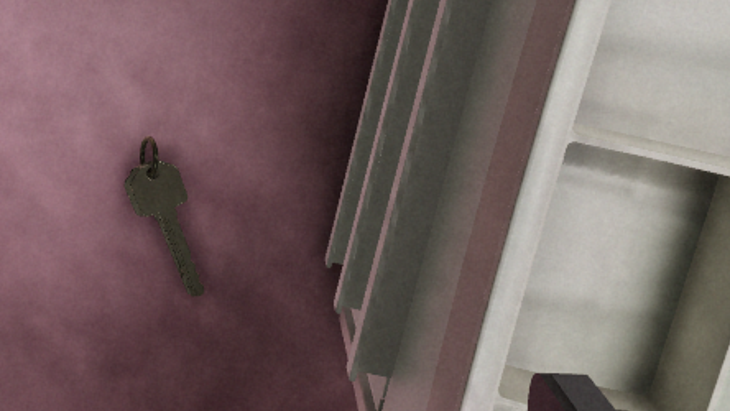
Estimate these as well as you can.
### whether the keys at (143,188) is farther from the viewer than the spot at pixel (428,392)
Yes

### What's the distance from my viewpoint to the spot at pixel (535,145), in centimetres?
~21 centimetres

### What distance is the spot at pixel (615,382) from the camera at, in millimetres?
~243 millimetres

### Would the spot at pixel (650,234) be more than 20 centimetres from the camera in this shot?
Yes

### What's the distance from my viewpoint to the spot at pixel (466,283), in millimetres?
~240 millimetres

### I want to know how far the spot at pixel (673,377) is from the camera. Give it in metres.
~0.23 metres

